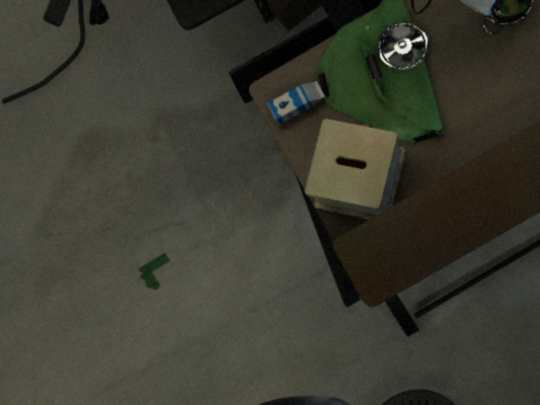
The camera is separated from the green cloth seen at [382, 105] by 4.56 m.
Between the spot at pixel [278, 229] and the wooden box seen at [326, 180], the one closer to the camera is the wooden box seen at [326, 180].
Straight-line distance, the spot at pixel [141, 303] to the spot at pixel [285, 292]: 0.33 m.
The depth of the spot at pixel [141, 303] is 5.32 m.
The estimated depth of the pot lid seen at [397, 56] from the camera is 4.57 m.
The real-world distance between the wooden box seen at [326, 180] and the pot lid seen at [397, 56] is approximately 0.31 m.
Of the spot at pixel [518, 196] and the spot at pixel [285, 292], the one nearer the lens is the spot at pixel [518, 196].
